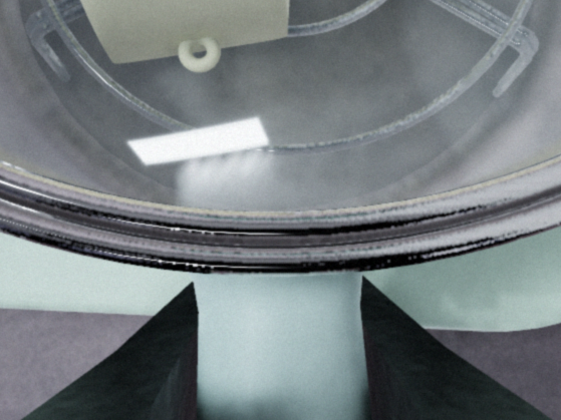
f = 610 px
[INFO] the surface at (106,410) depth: 7.9 cm
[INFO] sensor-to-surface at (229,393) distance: 8.2 cm
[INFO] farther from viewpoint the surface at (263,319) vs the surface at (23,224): the surface at (263,319)
